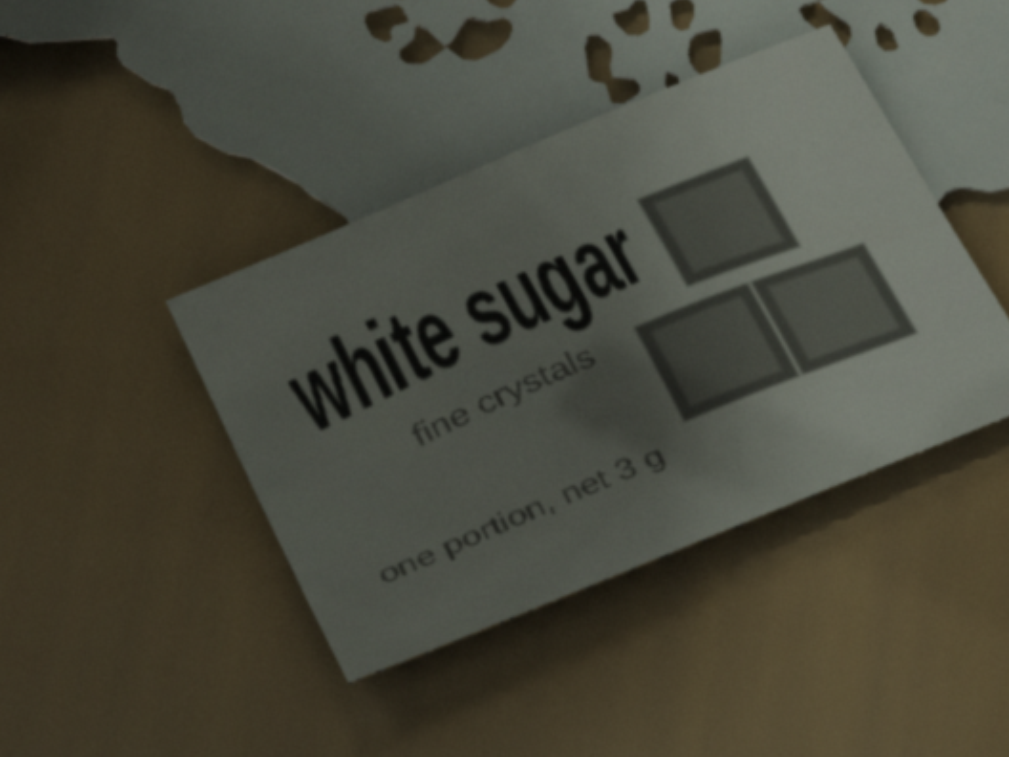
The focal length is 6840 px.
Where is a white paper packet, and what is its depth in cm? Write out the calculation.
Position in the image: (415, 484)
Edge pixels: (254, 489), (942, 211)
Size in the image = sqrt((942 - 254)^2 + (489 - 211)^2) = 742 px
Real size ≈ 5.5 cm
Depth = focal length * real size / size in the image = 6840 * 5.5 / 742 = 50.7 cm
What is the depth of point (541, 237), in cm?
50.9
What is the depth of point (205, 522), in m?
0.504
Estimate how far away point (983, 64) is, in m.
0.517
